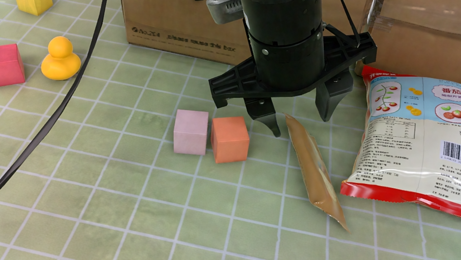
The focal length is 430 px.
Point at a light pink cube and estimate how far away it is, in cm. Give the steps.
Position in the image: (187, 125)
Endpoints: (188, 153), (192, 110)
Size in pixels = √((192 - 188)² + (153 - 110)²) = 43 px
Actual size ≈ 4.8 cm
Depth = focal length · actual size / size in pixels = 430 · 4.8 / 43 = 48.0 cm
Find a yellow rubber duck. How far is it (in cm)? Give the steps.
Position in the image: (61, 51)
Endpoints: (55, 79), (69, 41)
Size in pixels = √((69 - 55)² + (79 - 41)²) = 40 px
Actual size ≈ 5.2 cm
Depth = focal length · actual size / size in pixels = 430 · 5.2 / 40 = 55.9 cm
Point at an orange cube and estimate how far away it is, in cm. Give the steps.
Position in the image: (233, 133)
Endpoints: (228, 117), (231, 161)
Size in pixels = √((231 - 228)² + (161 - 117)²) = 44 px
Actual size ≈ 4.9 cm
Depth = focal length · actual size / size in pixels = 430 · 4.9 / 44 = 47.9 cm
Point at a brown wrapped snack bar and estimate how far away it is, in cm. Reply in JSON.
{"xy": [308, 144], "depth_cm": 45.4}
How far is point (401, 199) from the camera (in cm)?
43.8
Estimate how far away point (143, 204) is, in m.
0.432
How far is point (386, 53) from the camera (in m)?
0.561
